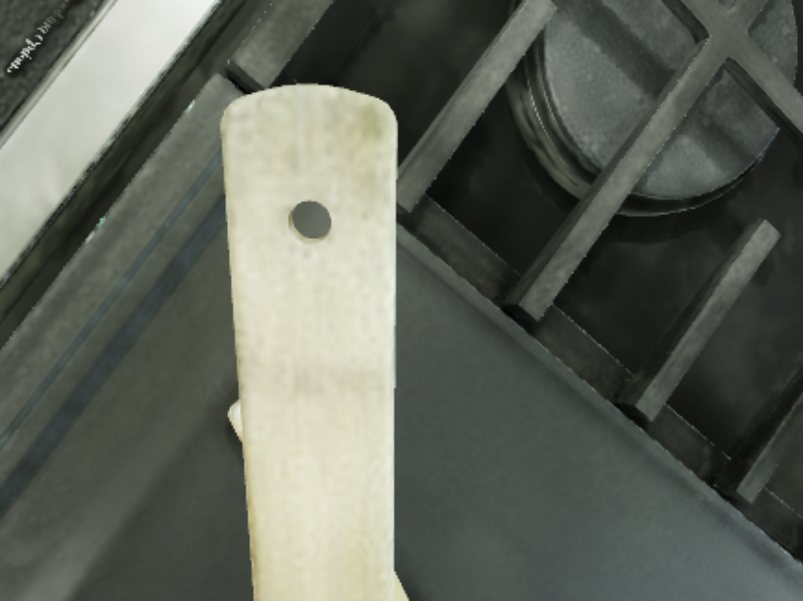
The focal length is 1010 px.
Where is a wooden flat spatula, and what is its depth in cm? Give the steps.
Position in the image: (326, 313)
Edges: (248, 508), (393, 508)
Apparent size = 393 - 248 = 145 px
Actual size ≈ 2.3 cm
Distance from the camera = focal length · actual size / apparent size = 1010 · 2.3 / 145 = 16.0 cm
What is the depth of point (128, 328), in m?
0.31
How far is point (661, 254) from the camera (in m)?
0.42
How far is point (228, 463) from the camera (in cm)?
33.0
